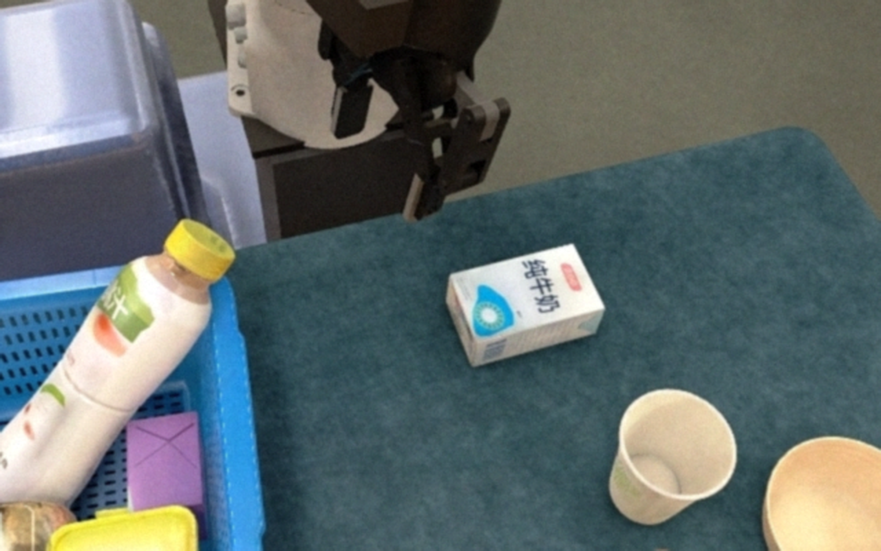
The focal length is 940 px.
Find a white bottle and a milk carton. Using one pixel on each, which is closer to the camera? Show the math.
White bottle: at (58, 456), depth ≈ 59.7 cm
Milk carton: at (549, 296), depth ≈ 72.5 cm
Depths: 59.7 < 72.5
Closer: white bottle
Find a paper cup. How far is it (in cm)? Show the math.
Position in the image: (686, 448)
Opposite edges: (609, 482), (725, 419)
Apparent size = sqrt((725 - 609)^2 + (482 - 419)^2) = 132 px
Actual size ≈ 9.5 cm
Distance from the camera = focal length * actual size / apparent size = 940 * 9.5 / 132 = 67.7 cm
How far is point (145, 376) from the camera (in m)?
0.59
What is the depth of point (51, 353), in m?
0.72
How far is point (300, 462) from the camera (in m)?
0.68
